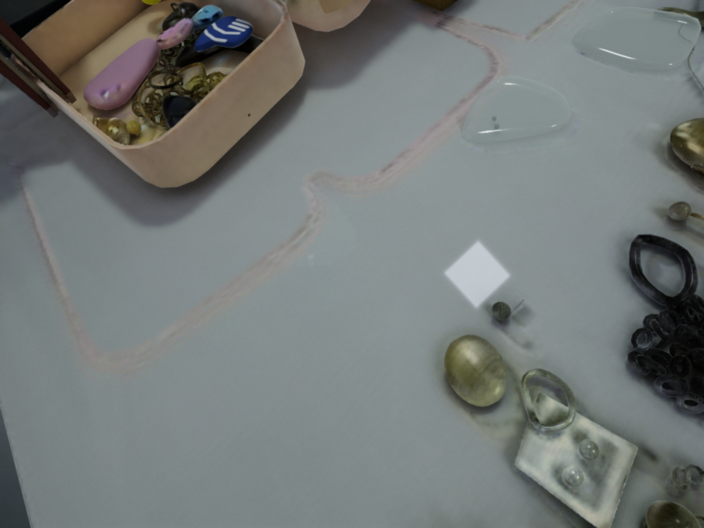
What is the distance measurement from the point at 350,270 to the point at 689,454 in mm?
118

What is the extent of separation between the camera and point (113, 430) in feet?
0.488

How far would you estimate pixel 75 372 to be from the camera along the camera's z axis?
0.164 meters

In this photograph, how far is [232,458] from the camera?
13.6 cm

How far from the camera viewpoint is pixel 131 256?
19.0 centimetres

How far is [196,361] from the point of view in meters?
0.156

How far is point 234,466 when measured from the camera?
0.135m

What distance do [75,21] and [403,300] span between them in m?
0.279

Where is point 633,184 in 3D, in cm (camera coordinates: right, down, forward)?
(11.0, -3.1, 15.9)

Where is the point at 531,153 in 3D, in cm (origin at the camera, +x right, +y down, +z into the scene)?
(7.7, -4.8, 17.6)

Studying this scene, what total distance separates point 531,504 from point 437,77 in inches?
7.54

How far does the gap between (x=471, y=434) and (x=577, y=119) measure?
0.143 metres

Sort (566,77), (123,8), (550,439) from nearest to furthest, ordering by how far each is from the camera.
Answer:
(550,439), (566,77), (123,8)

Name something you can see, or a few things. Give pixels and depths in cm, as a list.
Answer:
- gold oval ornament (480, 364): 13.0 cm
- oval ring (556, 381): 12.5 cm
- earring card (592, 478): 11.0 cm
- light blue charm (203, 19): 23.6 cm

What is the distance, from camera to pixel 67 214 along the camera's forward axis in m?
0.213

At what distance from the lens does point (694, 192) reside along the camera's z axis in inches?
6.02

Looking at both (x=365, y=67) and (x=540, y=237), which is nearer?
(x=540, y=237)

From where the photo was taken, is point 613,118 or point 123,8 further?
point 123,8
